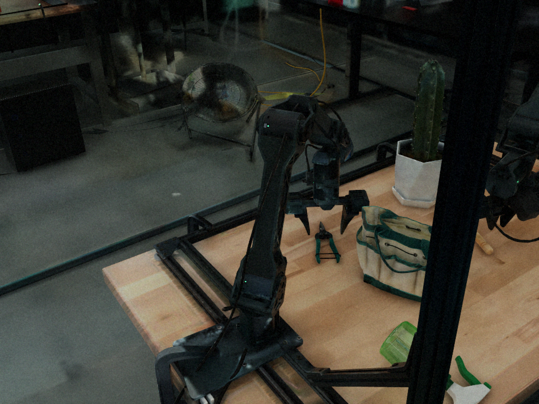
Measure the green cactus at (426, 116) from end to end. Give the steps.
Physical span ≈ 25.0 cm
Endpoints: (423, 160), (432, 60)
Span in pixels = √((432 − 423)² + (160 − 60)²) = 100 px
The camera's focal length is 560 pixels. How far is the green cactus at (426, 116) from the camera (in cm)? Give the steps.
Depth = focal length × physical span / span in pixels = 560 × 25.0 / 100 = 140.0 cm
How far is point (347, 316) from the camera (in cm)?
111.7
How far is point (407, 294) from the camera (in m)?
1.144
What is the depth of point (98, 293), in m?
2.498
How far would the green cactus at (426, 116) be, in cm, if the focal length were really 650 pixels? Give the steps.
Depth = focal length × physical span / span in pixels = 650 × 25.0 / 100 = 162.5 cm
